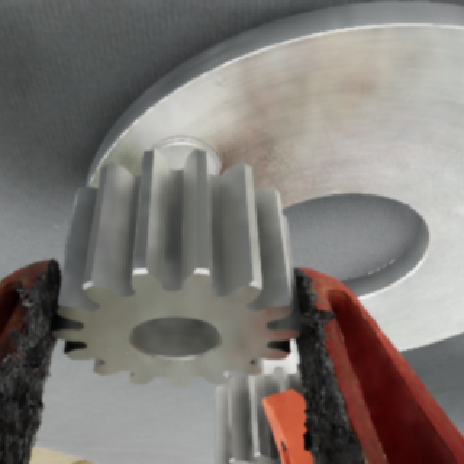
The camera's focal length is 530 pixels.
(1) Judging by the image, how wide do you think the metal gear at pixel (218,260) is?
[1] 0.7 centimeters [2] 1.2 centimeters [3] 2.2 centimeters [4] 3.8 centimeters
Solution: 4
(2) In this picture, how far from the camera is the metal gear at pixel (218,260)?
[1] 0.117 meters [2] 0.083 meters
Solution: 2
